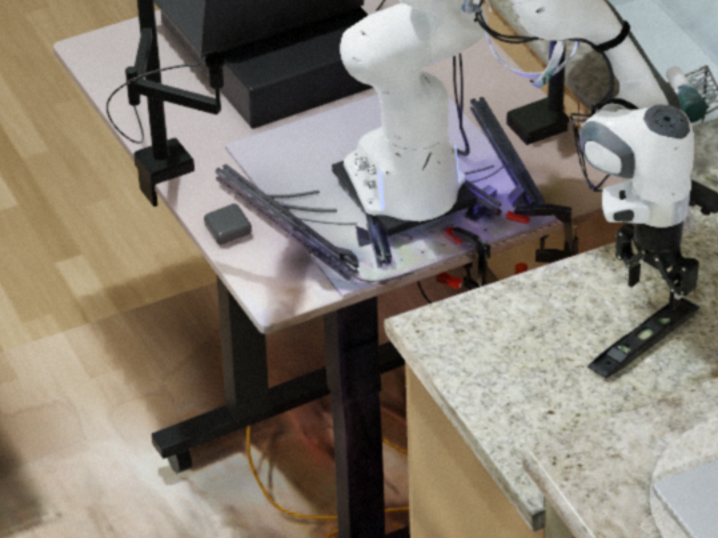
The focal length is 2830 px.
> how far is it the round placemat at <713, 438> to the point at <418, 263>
75 centimeters
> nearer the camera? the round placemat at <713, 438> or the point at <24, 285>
the round placemat at <713, 438>
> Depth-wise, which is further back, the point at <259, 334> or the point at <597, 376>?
the point at <259, 334>
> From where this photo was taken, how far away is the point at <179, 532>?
540 centimeters
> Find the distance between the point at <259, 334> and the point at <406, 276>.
73 centimeters
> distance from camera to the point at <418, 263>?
471 centimeters
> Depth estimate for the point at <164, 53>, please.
519 centimeters
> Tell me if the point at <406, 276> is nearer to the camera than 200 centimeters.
no
